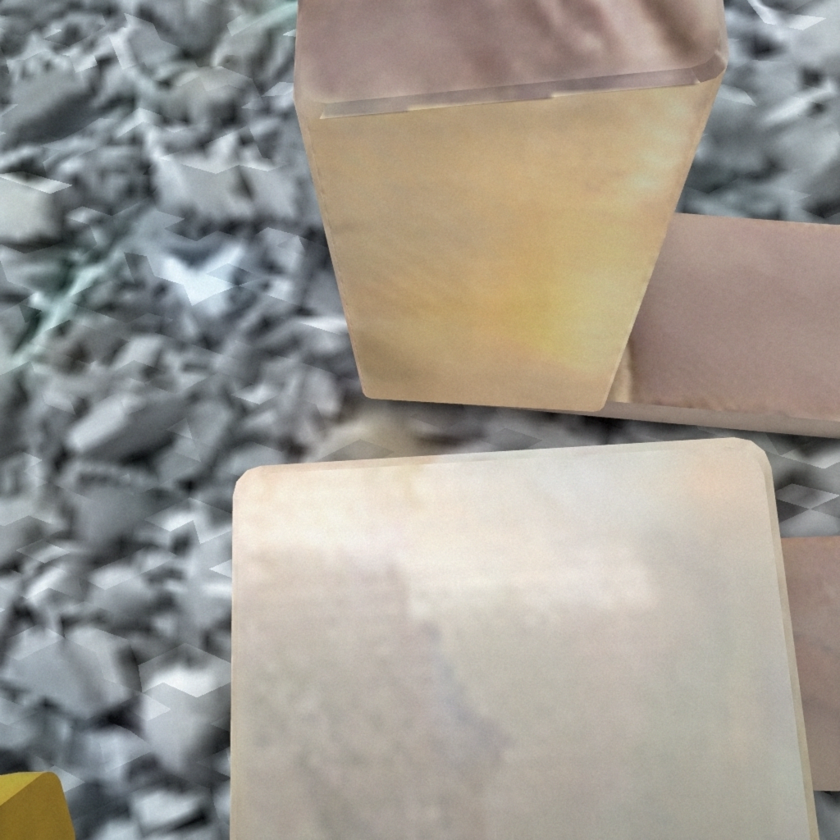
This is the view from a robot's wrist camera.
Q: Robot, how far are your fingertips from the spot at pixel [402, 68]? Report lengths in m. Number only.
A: 0.082
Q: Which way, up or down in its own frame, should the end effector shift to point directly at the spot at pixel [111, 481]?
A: down
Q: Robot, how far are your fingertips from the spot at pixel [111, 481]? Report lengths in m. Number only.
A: 0.149
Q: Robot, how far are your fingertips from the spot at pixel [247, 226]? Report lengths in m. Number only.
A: 0.172
